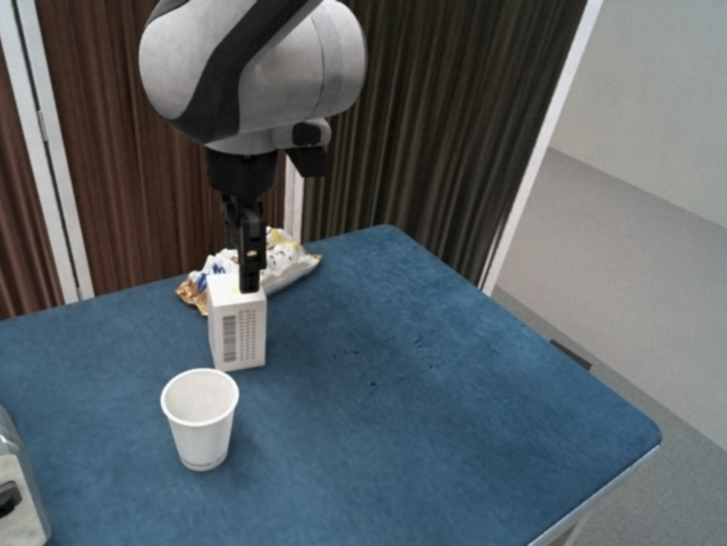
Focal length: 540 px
Measured point to point, the white paper cup at (192,413) and the white box at (239,318) are 12 centimeters apart.
From the viewpoint of this photo, the white box at (239,318) is 64 centimeters away.
Behind the spot at (381,157), at a greater camera distance, sits the spot at (571,347), by 74 centimeters.
As for the spot at (234,276) and the spot at (328,489), the farther away is the spot at (234,276).
The additional distance from the camera to the spot at (327,382), beyond the white paper cup at (192,413), is 11 centimeters.
Checking the spot at (573,60) against the spot at (503,270), the farther from the camera turns out to be the spot at (503,270).
The vector from the spot at (503,270) to the spot at (234,276) has a length of 190 centimeters.
